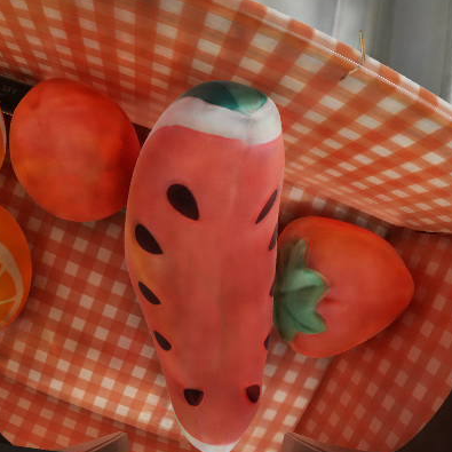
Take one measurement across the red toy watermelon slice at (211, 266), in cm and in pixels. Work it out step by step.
True span ≈ 4.9 cm
Endpoints: (125, 260), (274, 272)
Span in pixels = √((274 − 125)² + (272 − 260)²) = 149 px
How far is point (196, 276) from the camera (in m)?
0.125
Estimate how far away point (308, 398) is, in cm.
18.2
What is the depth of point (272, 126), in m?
0.101
